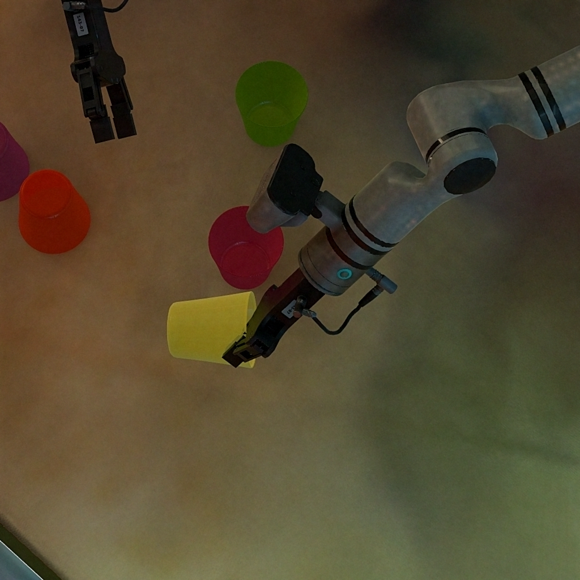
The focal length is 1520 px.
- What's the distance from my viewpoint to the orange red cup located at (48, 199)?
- Roughly 1.53 metres.
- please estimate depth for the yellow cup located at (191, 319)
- About 1.47 metres from the camera.
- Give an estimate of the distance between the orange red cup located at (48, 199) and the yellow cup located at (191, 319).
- It comes to 0.20 metres.
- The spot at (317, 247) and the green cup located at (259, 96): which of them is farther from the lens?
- the green cup located at (259, 96)
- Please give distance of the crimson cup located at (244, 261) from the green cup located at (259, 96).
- Straight line: 0.19 metres.
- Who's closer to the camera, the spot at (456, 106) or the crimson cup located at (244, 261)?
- Should be the spot at (456, 106).
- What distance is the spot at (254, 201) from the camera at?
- The depth is 1.32 metres.
